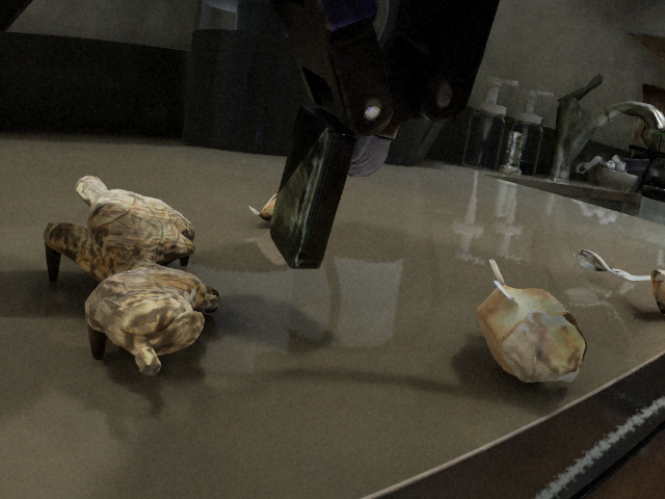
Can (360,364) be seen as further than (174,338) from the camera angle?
Yes

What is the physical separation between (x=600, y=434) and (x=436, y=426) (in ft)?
0.232

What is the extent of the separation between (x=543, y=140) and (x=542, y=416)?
3.825ft

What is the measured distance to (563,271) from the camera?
263 millimetres

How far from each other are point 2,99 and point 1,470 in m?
0.582

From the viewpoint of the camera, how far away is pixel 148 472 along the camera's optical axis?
3.08 inches

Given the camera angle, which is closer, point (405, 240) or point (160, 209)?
point (160, 209)

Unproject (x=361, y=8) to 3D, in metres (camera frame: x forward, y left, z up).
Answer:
(0.110, -0.006, 0.049)

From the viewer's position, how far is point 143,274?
0.116m

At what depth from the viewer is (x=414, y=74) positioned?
0.134 meters

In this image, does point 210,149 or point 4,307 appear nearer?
point 4,307

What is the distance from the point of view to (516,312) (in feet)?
0.412

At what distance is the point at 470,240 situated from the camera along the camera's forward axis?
0.301 metres

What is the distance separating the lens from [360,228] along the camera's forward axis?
0.936 ft

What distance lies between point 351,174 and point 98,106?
55.1cm

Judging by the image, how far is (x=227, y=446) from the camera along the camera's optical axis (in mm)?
89

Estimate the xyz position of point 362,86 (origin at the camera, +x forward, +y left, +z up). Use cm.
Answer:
(12.4, -0.7, 3.6)
